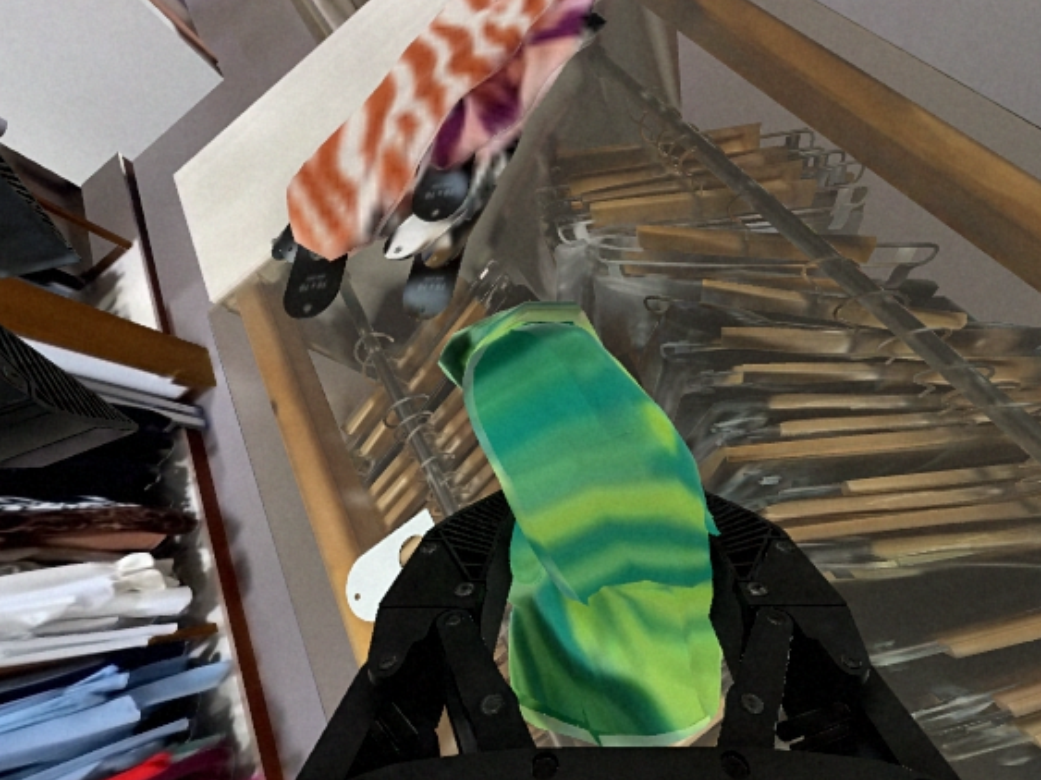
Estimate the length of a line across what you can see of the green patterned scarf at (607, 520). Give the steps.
True size ≈ 6.7 cm
Edges: (510, 542), (706, 499)
Size in pixels = √((706 − 510)² + (542 − 499)²) = 201 px
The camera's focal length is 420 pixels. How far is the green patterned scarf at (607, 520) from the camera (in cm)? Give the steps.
Distance = focal length × true size ÷ size in pixels = 420 × 6.7 ÷ 201 = 14.0 cm
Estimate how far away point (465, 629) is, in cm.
9.4
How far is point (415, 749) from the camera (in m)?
0.077
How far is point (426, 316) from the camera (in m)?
0.350
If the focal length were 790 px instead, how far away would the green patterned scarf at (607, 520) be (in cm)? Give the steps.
Distance = focal length × true size ÷ size in pixels = 790 × 6.7 ÷ 201 = 26.3 cm
